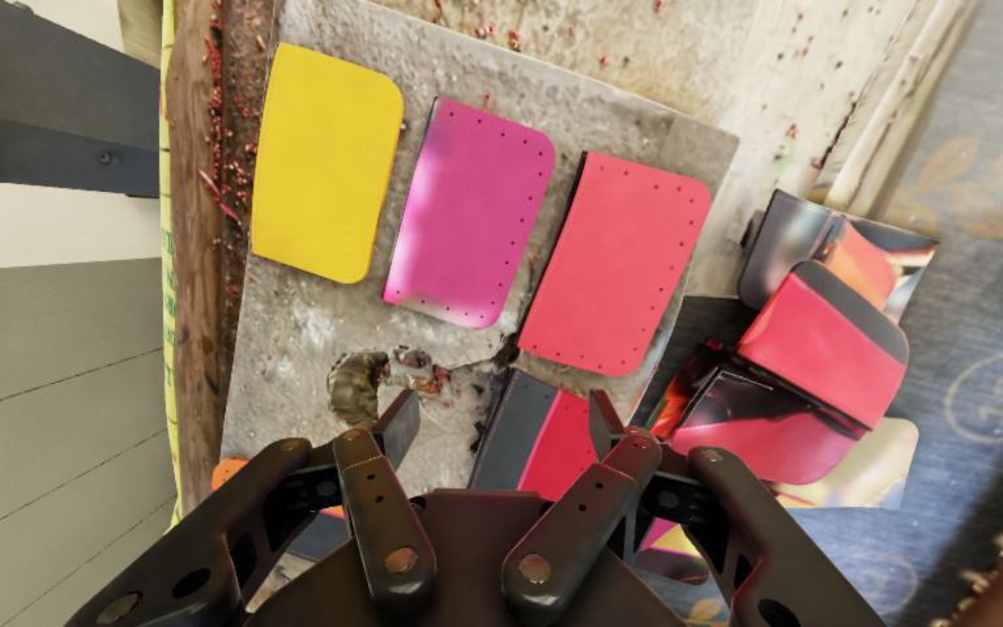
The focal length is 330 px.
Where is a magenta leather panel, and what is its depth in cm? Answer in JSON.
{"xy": [460, 280], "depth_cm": 18.8}
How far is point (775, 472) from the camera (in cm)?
22.5
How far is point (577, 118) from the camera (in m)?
0.168
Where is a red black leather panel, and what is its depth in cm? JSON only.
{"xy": [866, 362], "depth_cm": 19.6}
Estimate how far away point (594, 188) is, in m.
0.166
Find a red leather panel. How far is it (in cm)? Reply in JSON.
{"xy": [589, 295], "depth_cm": 18.0}
